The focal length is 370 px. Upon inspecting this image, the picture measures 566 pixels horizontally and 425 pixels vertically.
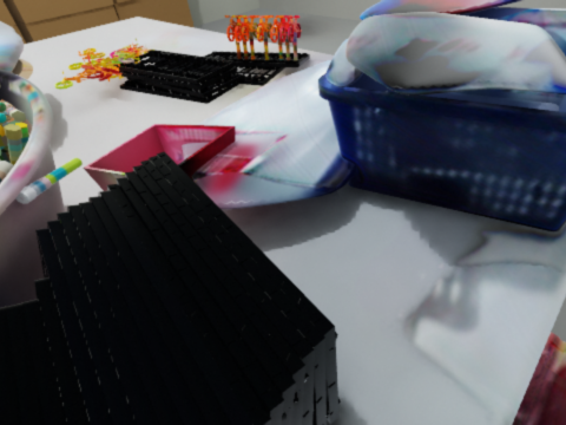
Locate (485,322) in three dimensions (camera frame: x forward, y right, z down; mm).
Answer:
(269, 157, 85)

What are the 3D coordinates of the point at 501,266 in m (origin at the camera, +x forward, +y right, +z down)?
(0.307, 0.194, 0.048)

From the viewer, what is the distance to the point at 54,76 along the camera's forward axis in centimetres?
87.6

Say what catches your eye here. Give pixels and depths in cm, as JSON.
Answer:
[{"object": "black tray", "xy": [27, 398], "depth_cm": 17.0}, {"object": "blue plastic basket", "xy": [548, 118], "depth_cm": 25.4}]

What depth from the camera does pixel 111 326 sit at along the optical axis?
0.193 metres

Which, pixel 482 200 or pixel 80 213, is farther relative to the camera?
pixel 482 200

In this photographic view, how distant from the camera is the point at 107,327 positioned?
192 millimetres

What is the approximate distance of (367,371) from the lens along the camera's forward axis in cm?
25.6

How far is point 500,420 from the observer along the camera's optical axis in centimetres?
21.8

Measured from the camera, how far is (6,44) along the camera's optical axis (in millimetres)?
596

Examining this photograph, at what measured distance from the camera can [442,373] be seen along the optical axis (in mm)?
245

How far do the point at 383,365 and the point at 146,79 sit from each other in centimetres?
66.8

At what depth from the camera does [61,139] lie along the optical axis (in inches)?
24.09

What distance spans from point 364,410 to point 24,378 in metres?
0.188

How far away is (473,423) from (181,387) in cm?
18.2

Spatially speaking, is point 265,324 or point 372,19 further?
point 372,19

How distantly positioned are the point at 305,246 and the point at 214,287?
6.68 inches

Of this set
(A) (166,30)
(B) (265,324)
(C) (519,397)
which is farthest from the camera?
(A) (166,30)
